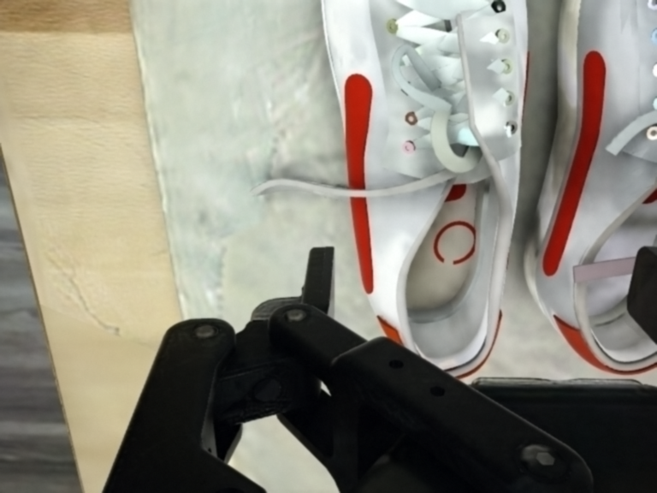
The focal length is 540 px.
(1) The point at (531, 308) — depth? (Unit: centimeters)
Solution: The camera sees the point at (531, 308) at a depth of 31.1cm.
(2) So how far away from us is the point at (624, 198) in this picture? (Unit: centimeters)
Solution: Looking through the camera, the point at (624, 198) is about 21.2cm away.
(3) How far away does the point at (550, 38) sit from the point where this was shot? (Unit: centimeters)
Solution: The image puts the point at (550, 38) at a depth of 24.8cm.
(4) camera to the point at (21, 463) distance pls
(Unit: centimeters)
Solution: The distance between the lens and the point at (21, 463) is 158.9cm.
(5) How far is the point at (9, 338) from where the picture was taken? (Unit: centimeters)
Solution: The distance from the camera to the point at (9, 338) comes out to 139.6cm.
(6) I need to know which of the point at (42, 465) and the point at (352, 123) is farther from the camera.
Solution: Of the point at (42, 465) and the point at (352, 123), the one with the larger depth is the point at (42, 465).
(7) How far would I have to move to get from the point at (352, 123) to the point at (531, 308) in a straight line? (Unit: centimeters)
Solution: Measured in 3D, the distance from the point at (352, 123) to the point at (531, 308) is 16.1cm.
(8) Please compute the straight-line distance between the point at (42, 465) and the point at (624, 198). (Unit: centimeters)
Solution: Going straight from the point at (42, 465) to the point at (624, 198) covers 180.6cm.
